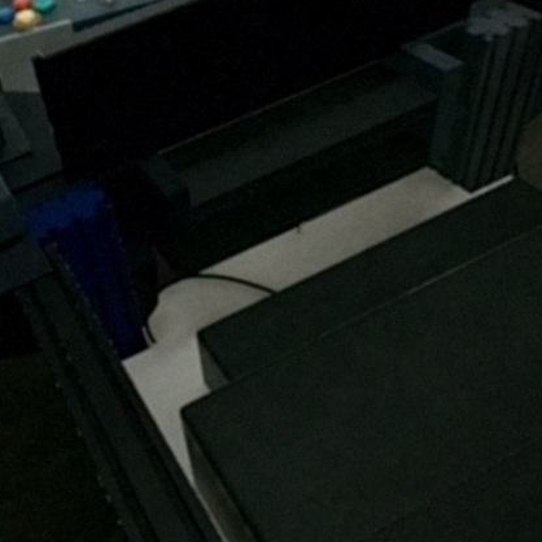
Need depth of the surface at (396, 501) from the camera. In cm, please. roughly 39.1cm
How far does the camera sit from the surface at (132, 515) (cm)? roughly 31.9cm
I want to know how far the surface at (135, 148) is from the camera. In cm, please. roughly 51.6cm
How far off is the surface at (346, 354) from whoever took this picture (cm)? roughly 45.6cm
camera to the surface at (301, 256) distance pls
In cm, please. roughly 66.9cm
